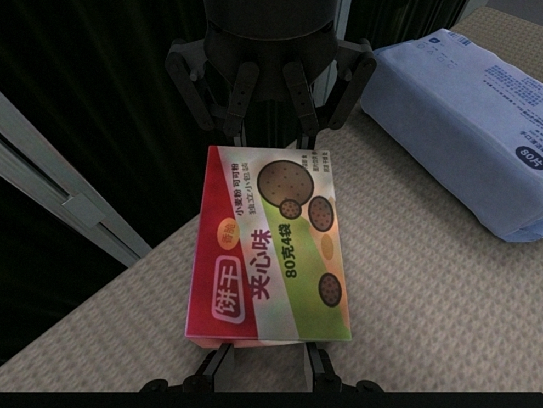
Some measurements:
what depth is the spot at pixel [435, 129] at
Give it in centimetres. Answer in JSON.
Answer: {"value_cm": 25.4}
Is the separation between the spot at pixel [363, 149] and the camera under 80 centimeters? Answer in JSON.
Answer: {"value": true}
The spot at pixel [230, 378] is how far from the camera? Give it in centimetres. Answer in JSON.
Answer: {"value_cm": 18.4}
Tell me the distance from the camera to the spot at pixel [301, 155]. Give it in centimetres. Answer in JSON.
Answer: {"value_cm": 23.9}
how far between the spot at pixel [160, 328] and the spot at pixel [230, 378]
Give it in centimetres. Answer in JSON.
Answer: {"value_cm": 6.9}
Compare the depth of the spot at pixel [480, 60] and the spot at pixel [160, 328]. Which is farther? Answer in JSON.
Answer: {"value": "spot at pixel [480, 60]"}
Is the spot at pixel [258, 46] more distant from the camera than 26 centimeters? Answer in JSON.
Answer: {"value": false}
